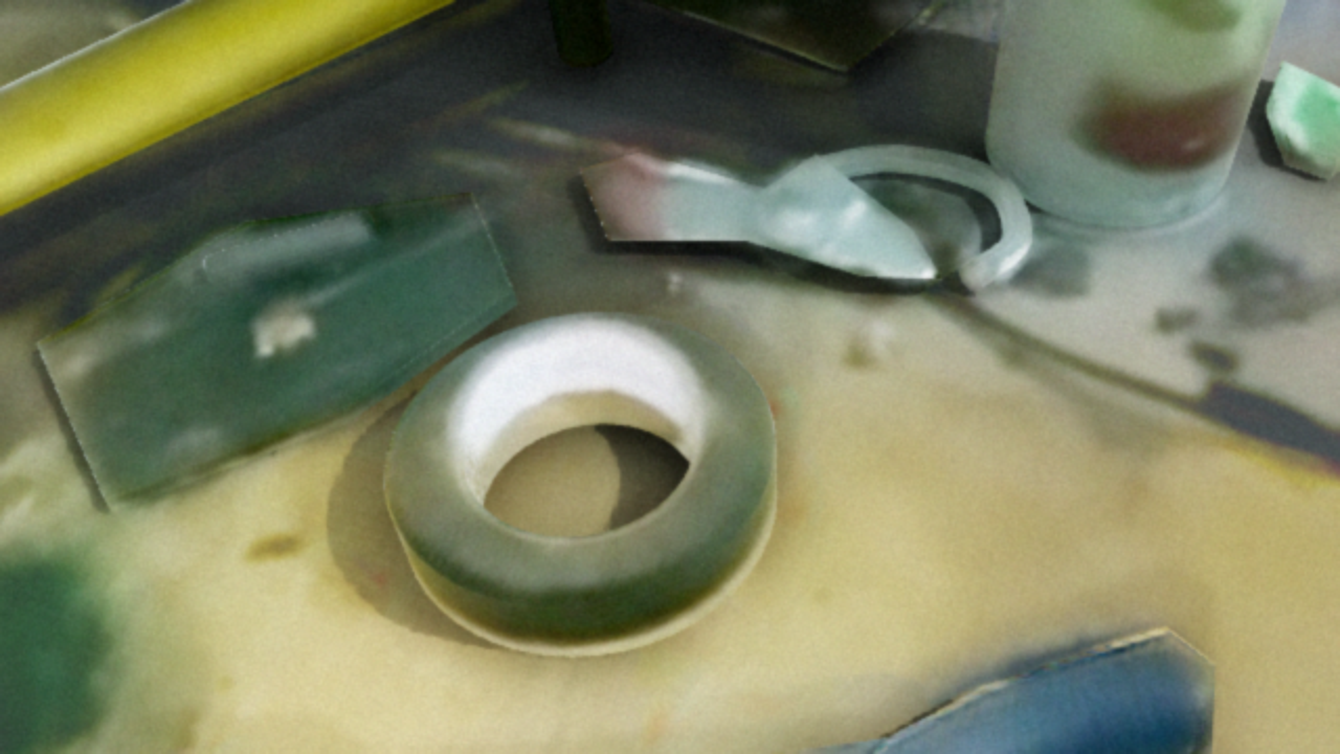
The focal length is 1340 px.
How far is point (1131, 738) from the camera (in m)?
0.20
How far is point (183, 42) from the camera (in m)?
0.27
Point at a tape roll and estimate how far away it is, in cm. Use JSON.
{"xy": [572, 355], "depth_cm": 24.5}
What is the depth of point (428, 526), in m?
0.22
